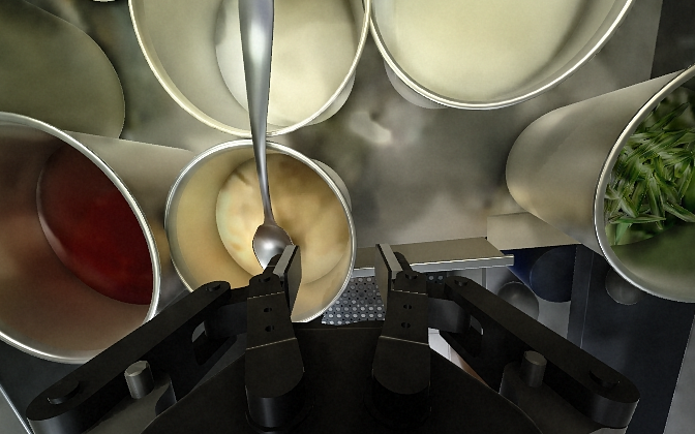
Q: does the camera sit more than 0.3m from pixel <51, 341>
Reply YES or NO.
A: NO.
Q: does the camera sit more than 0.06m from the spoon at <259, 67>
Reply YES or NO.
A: YES.
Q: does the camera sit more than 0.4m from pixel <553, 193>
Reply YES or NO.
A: NO.
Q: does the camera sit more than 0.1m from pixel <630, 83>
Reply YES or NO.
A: YES.
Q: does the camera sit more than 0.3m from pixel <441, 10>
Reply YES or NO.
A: NO.
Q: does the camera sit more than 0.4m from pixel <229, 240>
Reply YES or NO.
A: NO.
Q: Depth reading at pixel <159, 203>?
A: Around 0.172m.
